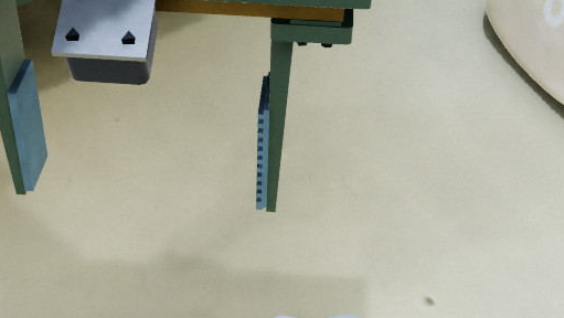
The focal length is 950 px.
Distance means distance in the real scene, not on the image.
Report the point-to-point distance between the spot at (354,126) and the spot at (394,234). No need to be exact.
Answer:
7 centimetres
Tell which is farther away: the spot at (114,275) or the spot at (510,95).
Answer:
the spot at (510,95)
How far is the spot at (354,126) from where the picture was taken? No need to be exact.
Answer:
51 centimetres
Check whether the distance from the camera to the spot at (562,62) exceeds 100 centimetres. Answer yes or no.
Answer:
no
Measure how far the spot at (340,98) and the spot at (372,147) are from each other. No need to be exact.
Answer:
4 centimetres
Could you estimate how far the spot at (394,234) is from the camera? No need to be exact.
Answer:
46 centimetres
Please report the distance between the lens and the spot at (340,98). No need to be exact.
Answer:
52 centimetres
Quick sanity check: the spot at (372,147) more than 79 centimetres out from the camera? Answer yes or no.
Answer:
no
